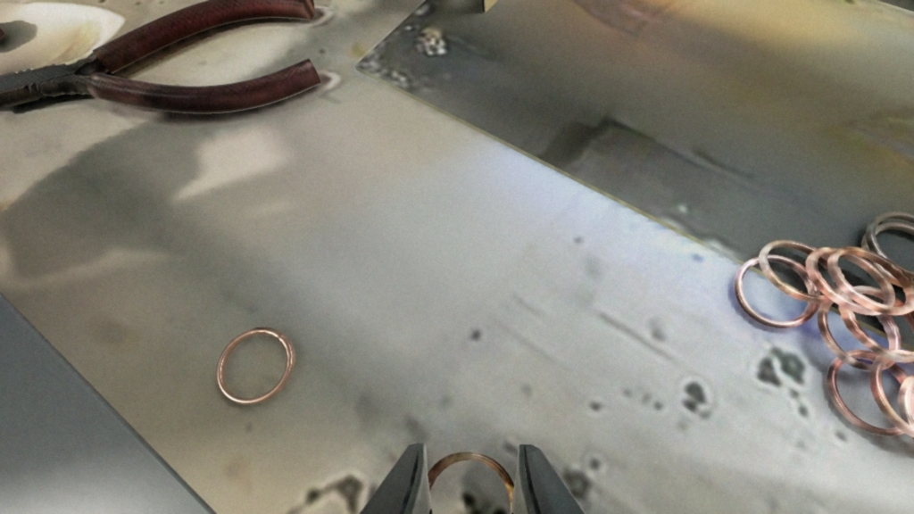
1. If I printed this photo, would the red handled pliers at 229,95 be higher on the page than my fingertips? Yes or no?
Yes.
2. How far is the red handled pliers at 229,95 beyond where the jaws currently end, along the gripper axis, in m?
0.09 m along the approach axis.
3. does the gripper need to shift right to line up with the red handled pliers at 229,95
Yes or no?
No
